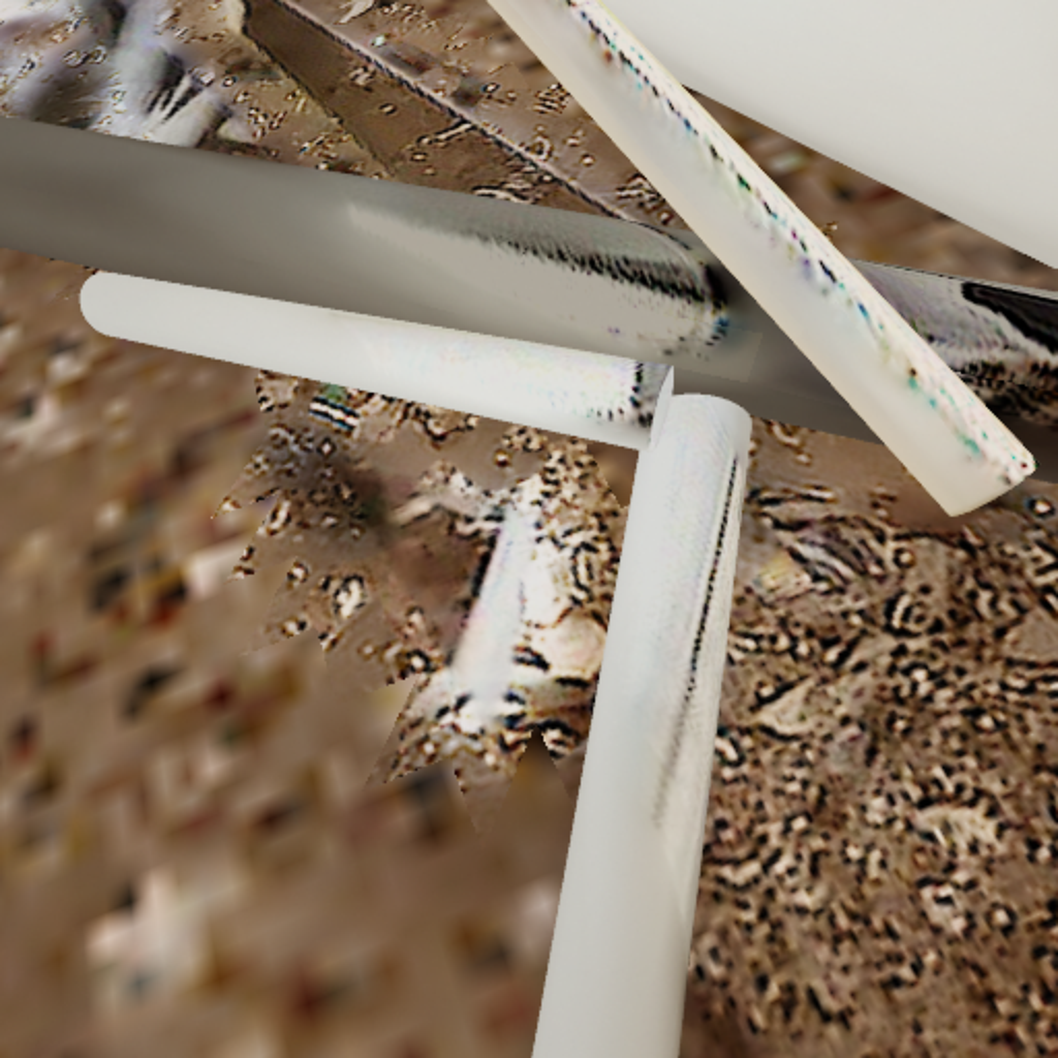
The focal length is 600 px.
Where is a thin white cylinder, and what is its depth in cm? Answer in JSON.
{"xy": [253, 333], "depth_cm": 19.2}
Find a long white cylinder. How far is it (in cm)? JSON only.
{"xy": [623, 837], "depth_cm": 13.4}
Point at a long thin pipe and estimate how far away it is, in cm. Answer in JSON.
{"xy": [854, 339], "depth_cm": 13.8}
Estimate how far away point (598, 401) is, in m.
0.154
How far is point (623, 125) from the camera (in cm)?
15.6
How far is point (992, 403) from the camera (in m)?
0.152
